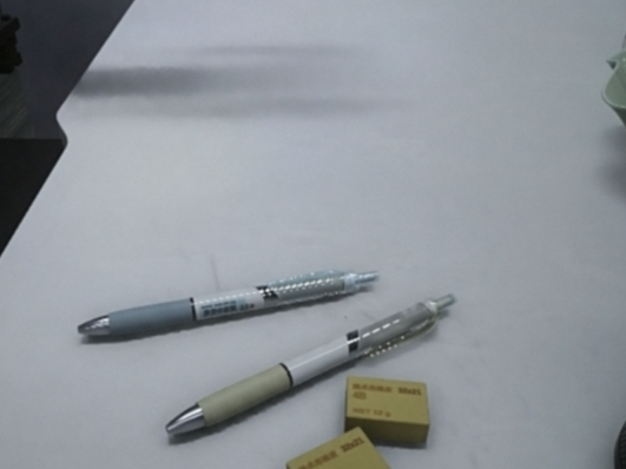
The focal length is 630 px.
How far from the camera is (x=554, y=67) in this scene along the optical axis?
0.57 m

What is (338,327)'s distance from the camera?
0.30 m

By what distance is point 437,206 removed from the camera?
0.39 metres

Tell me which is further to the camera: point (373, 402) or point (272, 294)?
point (272, 294)

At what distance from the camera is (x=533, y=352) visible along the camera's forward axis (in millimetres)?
295

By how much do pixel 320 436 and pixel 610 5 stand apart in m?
0.65

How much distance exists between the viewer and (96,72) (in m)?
0.56

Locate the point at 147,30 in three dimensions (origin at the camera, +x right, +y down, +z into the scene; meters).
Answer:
(-0.175, -0.217, 0.648)

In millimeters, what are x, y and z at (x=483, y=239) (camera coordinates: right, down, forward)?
(96, 3, 363)

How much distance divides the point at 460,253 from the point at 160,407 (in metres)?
0.18

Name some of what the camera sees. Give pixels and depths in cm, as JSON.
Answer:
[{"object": "beige grip pen", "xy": [341, 345], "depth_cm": 27.9}, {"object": "yellow eraser", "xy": [389, 415], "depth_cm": 24.8}, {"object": "blue-grey grip pen", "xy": [277, 290], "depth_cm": 30.7}]

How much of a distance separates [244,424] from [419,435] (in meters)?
0.07

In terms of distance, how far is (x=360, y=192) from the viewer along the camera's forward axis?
40.0 cm

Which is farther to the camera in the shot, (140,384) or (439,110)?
(439,110)

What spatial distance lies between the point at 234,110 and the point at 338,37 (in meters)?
0.19

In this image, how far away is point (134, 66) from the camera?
56.6cm

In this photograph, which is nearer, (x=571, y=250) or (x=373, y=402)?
(x=373, y=402)

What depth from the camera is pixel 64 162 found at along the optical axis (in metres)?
0.42
